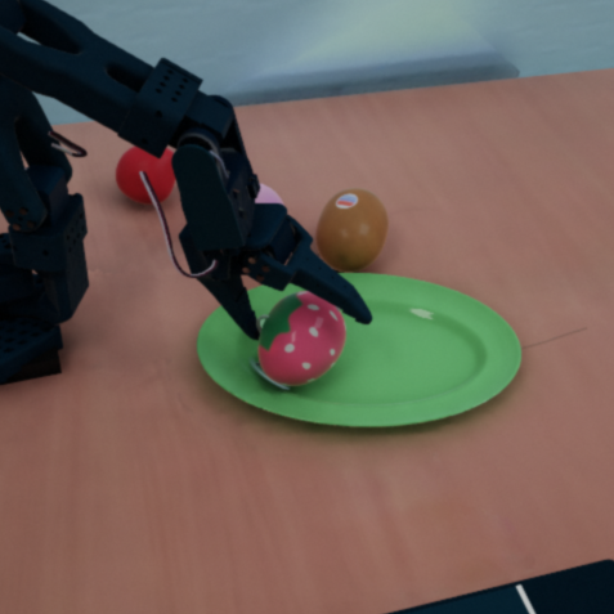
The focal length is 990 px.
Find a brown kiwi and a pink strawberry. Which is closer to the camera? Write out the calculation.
Brown kiwi: pixel (354, 232), depth ≈ 75.8 cm
Pink strawberry: pixel (312, 343), depth ≈ 65.1 cm
Depths: 65.1 < 75.8
Closer to the camera: pink strawberry
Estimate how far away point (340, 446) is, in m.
0.646
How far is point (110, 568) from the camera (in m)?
0.562
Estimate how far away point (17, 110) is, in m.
0.606
